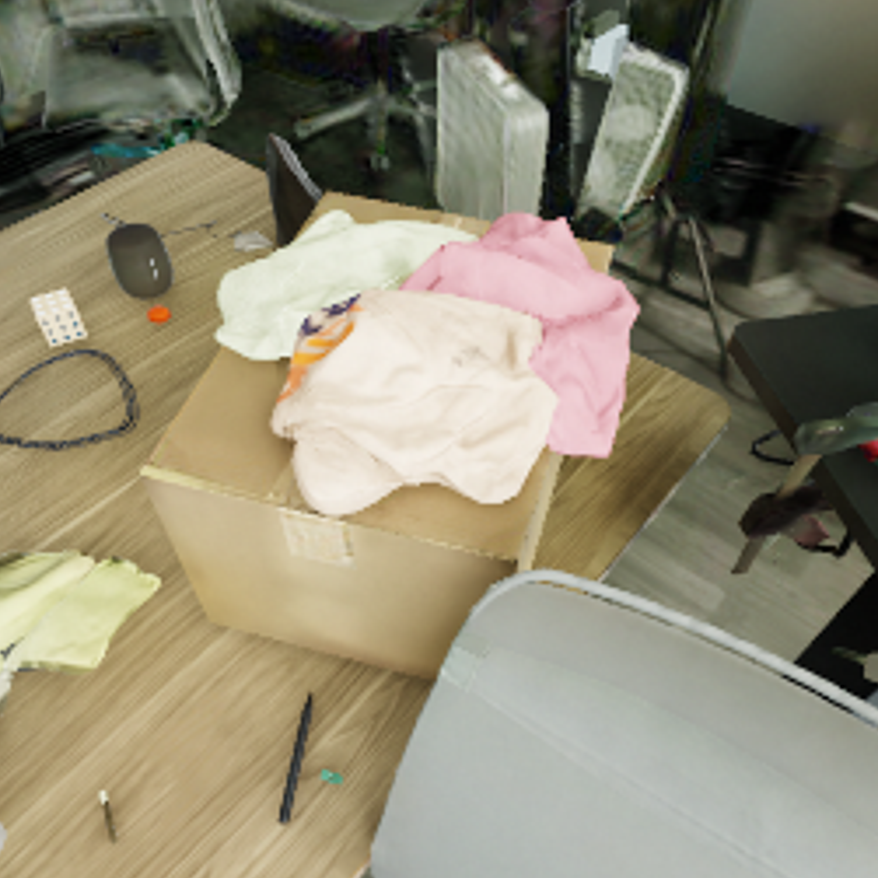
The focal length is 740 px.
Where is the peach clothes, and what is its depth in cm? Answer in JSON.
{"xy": [358, 418], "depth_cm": 61.3}
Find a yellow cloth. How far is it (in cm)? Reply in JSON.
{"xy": [22, 596], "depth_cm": 81.9}
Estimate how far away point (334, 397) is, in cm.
62.5
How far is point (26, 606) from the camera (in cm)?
81.8
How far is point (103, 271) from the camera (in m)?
1.251
